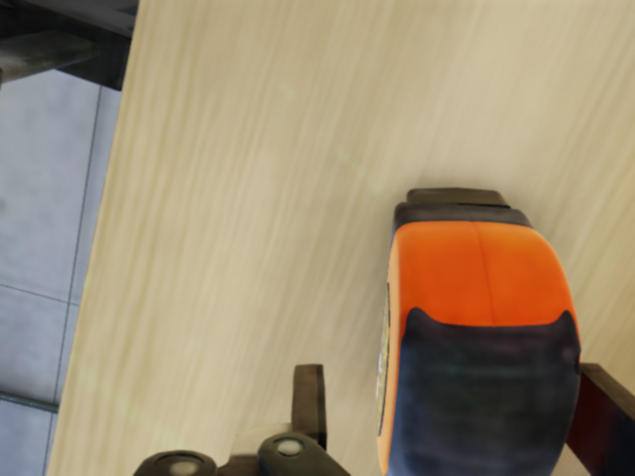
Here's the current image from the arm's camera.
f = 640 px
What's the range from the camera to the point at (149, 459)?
11.0 centimetres.
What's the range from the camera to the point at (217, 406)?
24.1 centimetres.
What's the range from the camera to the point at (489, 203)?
19.1 centimetres.
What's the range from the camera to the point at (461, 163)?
20.1 centimetres.
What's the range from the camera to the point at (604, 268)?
21.2 centimetres.
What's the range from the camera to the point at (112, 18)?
26.6 centimetres.
